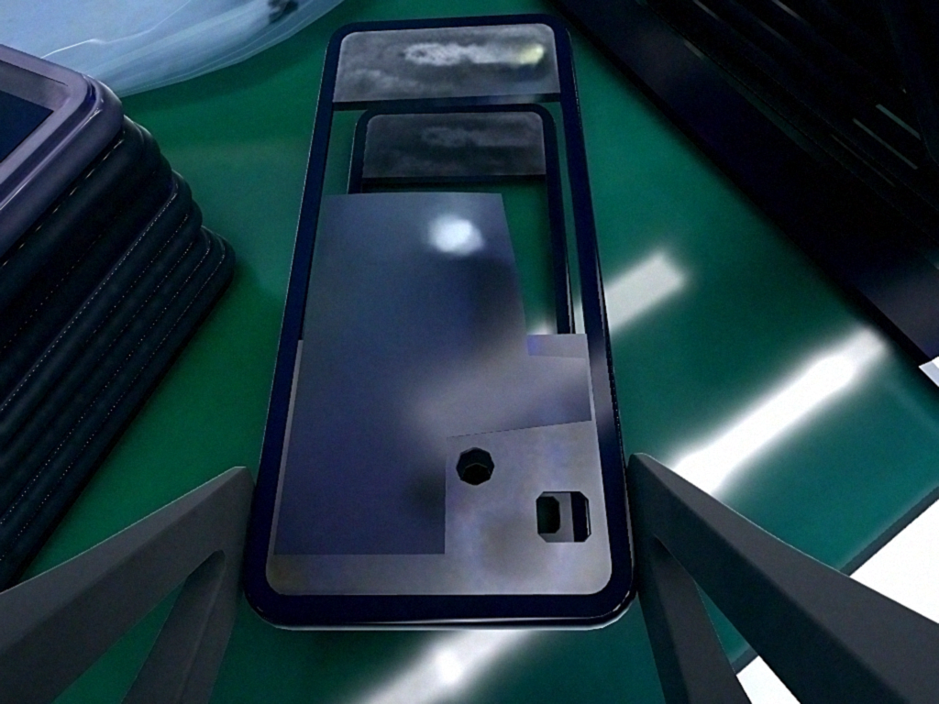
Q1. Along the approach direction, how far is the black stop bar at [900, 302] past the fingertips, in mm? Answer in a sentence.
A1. For the fingertips to be even with the black stop bar at [900, 302], the arm must advance 56mm.

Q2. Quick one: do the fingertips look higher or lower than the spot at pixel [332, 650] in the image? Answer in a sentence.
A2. The fingertips are higher in the image.

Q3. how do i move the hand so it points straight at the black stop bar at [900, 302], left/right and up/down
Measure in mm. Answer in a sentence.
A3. To center the black stop bar at [900, 302] on the tool axis, the gripper moves 128mm to the right and 15mm up.

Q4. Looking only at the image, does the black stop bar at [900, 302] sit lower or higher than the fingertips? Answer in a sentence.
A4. In the image, the black stop bar at [900, 302] appears higher than the fingertips.

